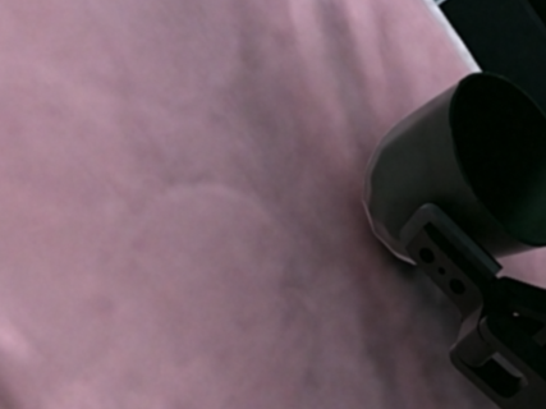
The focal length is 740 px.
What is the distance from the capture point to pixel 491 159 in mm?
343

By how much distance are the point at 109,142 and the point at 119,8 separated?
60mm

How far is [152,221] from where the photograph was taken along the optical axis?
0.889 feet

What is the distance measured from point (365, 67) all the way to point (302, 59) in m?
0.041

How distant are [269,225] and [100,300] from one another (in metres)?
0.079

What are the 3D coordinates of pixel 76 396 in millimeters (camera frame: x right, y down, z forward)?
(-61, 60, 235)

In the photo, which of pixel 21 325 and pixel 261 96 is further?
pixel 261 96

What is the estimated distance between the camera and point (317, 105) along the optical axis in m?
0.342

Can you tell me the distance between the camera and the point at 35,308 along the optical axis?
0.237 m

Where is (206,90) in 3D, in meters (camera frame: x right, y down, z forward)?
(-0.027, -0.047, 0.305)

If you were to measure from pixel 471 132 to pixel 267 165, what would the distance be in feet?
0.328

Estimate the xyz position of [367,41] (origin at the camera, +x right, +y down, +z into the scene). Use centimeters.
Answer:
(4.9, -8.3, 37.8)

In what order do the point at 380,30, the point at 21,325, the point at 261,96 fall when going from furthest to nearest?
1. the point at 380,30
2. the point at 261,96
3. the point at 21,325

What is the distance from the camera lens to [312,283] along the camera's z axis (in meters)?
0.307

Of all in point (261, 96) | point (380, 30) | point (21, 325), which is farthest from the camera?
point (380, 30)

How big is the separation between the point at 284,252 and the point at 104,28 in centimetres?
11.2

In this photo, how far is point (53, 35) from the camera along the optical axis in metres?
0.273

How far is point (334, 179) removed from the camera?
331 mm

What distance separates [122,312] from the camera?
253 mm

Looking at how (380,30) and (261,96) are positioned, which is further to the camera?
(380,30)

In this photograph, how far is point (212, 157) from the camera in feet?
0.976

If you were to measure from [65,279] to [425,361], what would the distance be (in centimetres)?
16.2
